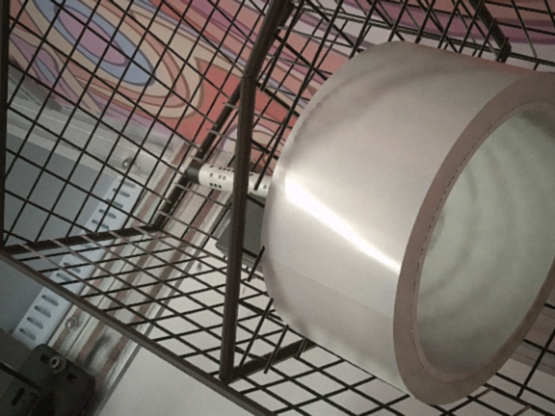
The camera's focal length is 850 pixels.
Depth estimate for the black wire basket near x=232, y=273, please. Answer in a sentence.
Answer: It's about 225 millimeters away.
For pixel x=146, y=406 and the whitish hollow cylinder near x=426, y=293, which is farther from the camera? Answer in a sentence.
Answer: The more distant is pixel x=146, y=406.
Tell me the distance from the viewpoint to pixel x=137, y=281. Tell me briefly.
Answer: Roughly 692 millimeters.
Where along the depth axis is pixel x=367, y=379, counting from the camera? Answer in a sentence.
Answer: It's 254 millimeters away.
